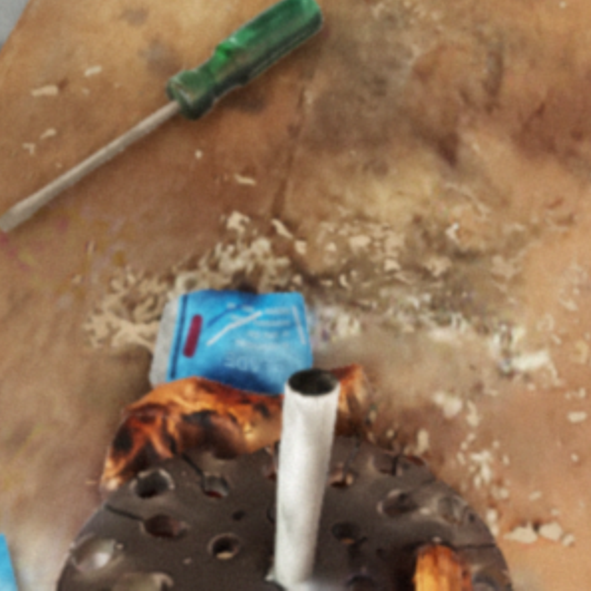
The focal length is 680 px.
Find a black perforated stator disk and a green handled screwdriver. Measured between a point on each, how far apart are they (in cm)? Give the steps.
Black perforated stator disk: at (251, 518), depth ≈ 23.2 cm
Green handled screwdriver: at (285, 20), depth ≈ 35.8 cm
Offset in the image plane ≈ 21.7 cm
Depth offset = 35.8 - 23.2 = 12.6 cm
Straight-line distance = √(offset in the image plane² + depth offset²) = √(21.7² + 12.6²) = 25.1 cm
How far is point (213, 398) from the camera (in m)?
0.27
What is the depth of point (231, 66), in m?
0.34
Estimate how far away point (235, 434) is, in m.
0.26
